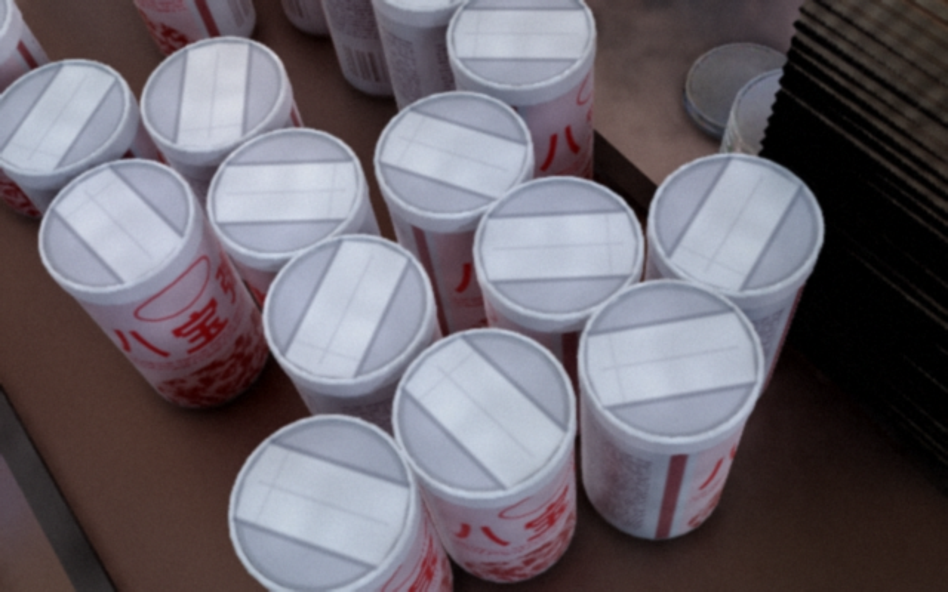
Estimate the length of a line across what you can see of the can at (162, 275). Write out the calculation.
Physical span ≈ 13.0 cm
Opposite edges: (74, 179), (256, 378)
Span in the image = √((256 − 74)² + (378 − 179)²) = 270 px
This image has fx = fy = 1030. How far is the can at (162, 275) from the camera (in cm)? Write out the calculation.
Distance from the camera = focal length × physical span ÷ span in the image = 1030 × 13.0 ÷ 270 = 49.6 cm
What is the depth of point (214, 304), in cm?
45.0
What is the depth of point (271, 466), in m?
0.362
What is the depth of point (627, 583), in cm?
44.7
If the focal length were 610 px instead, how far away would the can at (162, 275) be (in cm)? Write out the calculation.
Distance from the camera = focal length × physical span ÷ span in the image = 610 × 13.0 ÷ 270 = 29.4 cm
